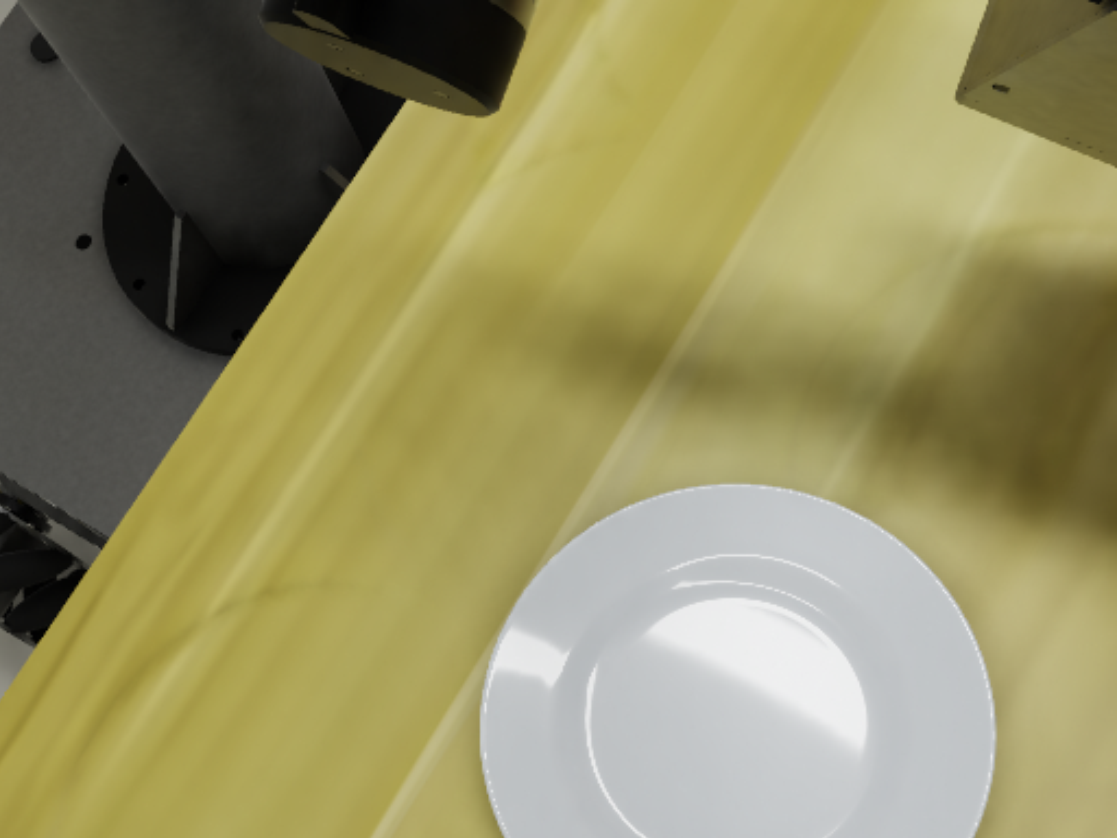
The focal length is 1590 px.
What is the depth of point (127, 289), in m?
1.080
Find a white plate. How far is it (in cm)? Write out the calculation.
Position in the image: (766, 644)
Opposite edges: (479, 734), (997, 734)
Size in pixels = 997 − 479 = 518 px
Physical size ≈ 14.4 cm
Distance from the camera = focal length × physical size ÷ size in pixels = 1590 × 14.4 ÷ 518 = 44.2 cm
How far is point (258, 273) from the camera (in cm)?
105.8
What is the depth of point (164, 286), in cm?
107.3
